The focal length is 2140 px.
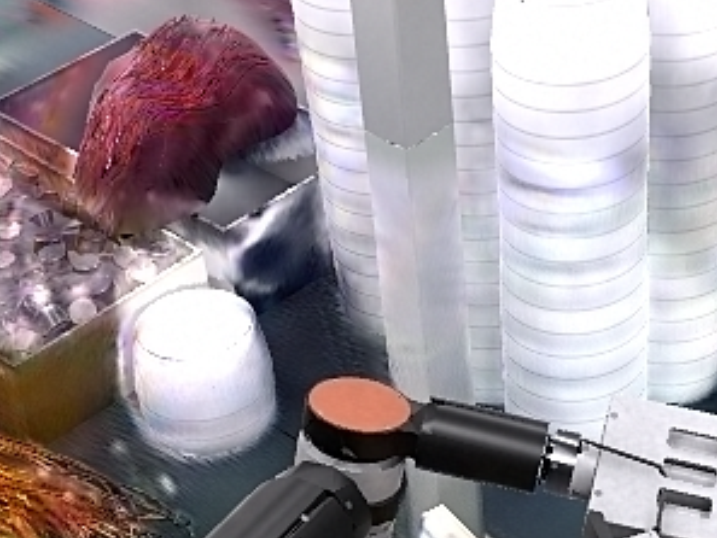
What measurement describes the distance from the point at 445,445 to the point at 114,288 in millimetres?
588

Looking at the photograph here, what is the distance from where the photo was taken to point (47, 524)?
171.6cm

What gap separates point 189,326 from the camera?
69.78 inches

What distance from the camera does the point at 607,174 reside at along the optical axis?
1548 mm

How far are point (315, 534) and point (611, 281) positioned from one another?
43.3 cm

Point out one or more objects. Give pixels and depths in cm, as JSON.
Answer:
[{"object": "grey metal post", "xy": [389, 39], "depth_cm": 132.3}]

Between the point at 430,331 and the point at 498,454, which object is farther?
the point at 430,331

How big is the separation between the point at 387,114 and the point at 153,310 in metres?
0.491

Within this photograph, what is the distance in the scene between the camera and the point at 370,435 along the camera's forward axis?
131.6 centimetres

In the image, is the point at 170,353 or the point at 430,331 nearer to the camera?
the point at 430,331

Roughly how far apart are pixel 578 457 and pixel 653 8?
16.40 inches

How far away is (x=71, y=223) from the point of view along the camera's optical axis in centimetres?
194.1

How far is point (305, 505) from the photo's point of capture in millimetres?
1275

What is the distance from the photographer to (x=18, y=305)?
182.8 cm

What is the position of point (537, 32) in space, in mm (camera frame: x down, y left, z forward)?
(-164, -124, 1488)

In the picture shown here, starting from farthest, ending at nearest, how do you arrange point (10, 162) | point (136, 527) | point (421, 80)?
1. point (10, 162)
2. point (136, 527)
3. point (421, 80)

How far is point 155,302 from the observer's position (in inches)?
71.09

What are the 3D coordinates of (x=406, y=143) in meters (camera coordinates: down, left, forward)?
(-0.080, -0.031, 1.364)
